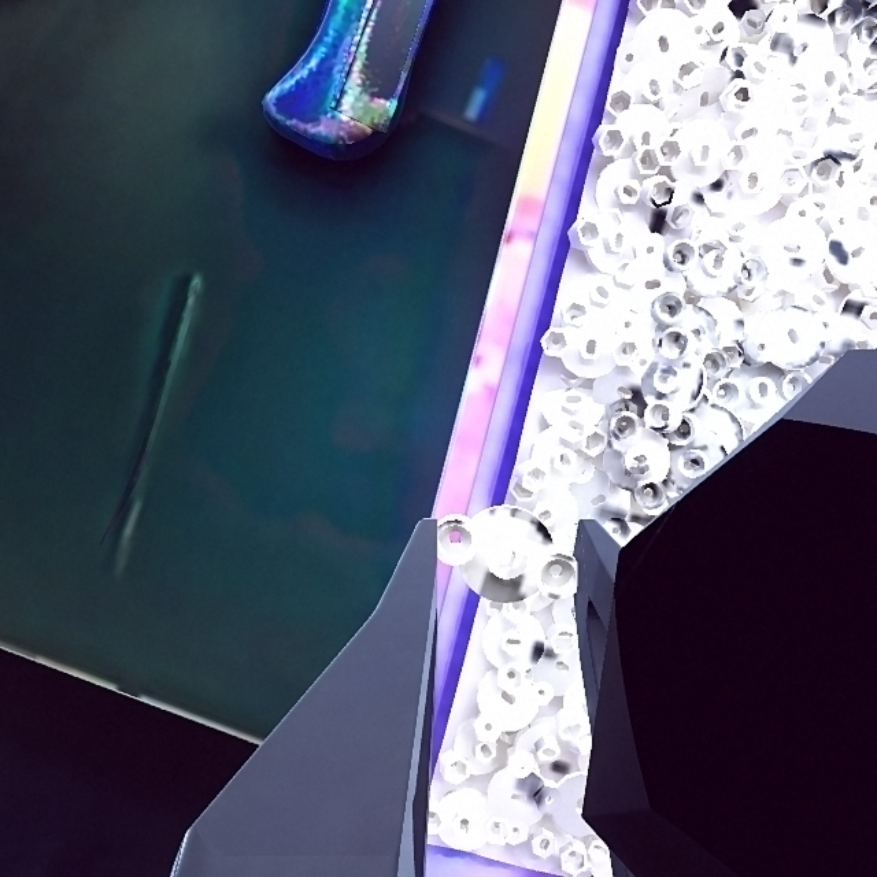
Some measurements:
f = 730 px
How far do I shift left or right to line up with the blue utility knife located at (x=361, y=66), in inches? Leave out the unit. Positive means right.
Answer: -1.4
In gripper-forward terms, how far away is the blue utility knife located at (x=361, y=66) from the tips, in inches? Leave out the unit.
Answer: 5.6
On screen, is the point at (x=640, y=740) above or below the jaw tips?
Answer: below
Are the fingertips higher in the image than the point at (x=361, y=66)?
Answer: no
